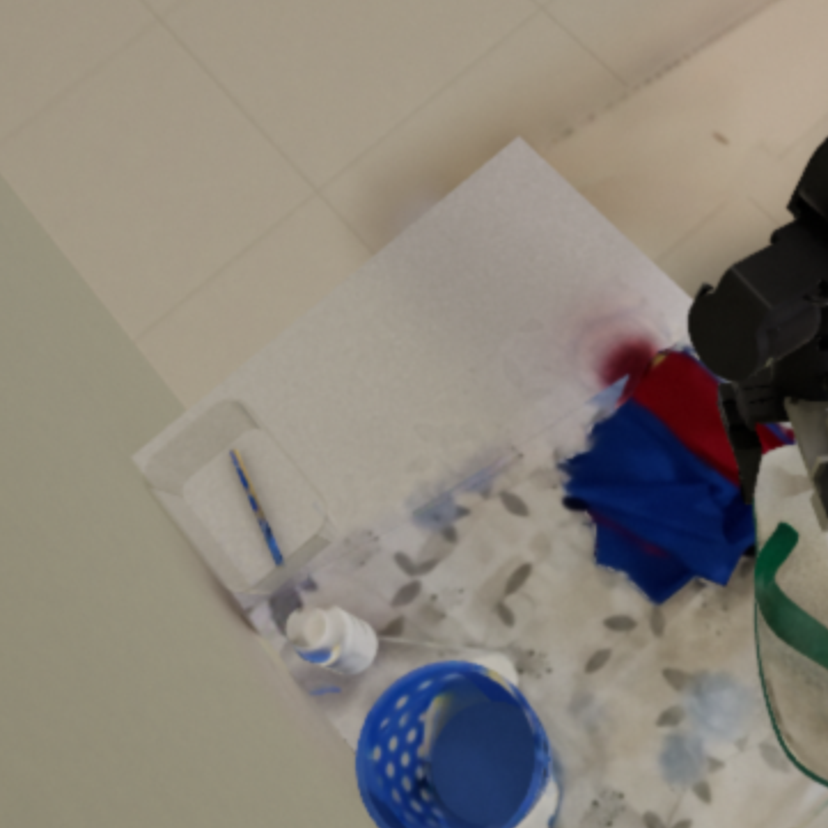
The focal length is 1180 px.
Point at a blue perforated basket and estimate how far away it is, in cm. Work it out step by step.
Position in the image: (450, 737)
Opposite edges: (383, 692), (516, 825)
Apparent size = √((516 - 383)² + (825 - 692)²) = 188 px
Physical size ≈ 13.9 cm
Distance = focal length × physical size / apparent size = 1180 × 13.9 / 188 = 87.2 cm
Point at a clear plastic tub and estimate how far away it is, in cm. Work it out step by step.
Position in the image: (186, 443)
Opposite edges: (181, 431), (295, 571)
Apparent size = √((295 - 181)² + (571 - 431)²) = 181 px
Physical size ≈ 15.5 cm
Distance = focal length × physical size / apparent size = 1180 × 15.5 / 181 = 101.0 cm
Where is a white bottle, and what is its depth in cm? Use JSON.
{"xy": [329, 634], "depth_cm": 87.8}
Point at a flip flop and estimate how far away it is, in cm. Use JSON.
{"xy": [806, 652], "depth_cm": 77.2}
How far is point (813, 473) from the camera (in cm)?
75.0
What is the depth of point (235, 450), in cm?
102.9
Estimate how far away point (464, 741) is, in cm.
93.2
